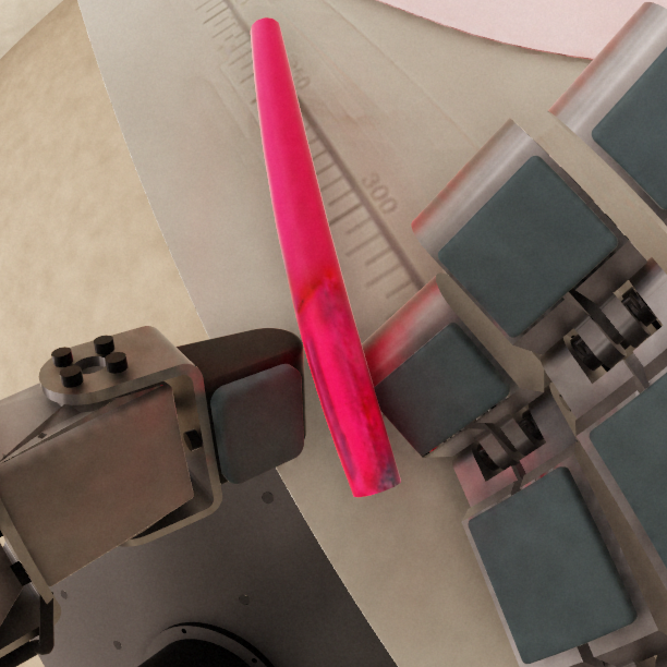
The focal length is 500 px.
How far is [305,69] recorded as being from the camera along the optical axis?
14.4cm

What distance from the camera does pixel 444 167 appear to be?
12.9cm

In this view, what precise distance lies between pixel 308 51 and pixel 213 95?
3.5 centimetres

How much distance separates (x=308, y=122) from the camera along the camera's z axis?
14.1 centimetres

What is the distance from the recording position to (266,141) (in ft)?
0.345

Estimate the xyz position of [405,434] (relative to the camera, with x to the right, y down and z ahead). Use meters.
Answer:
(0.013, 0.019, 0.092)

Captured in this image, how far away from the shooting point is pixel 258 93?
0.111m

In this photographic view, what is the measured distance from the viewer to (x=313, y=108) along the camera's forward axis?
0.465 feet

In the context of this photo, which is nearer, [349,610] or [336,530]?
[336,530]

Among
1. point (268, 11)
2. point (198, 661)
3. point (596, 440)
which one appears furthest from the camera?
point (198, 661)

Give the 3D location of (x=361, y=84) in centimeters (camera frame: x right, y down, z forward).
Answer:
(0.8, -7.5, 13.9)

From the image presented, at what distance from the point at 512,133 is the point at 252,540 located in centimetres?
50.8

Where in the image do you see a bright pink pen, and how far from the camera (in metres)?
(318,282), 0.092 metres

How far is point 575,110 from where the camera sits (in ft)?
0.198

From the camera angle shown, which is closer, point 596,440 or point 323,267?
point 596,440

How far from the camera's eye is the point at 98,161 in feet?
3.632

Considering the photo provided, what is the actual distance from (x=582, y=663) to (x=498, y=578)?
0.073 ft

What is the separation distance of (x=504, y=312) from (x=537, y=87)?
0.301ft
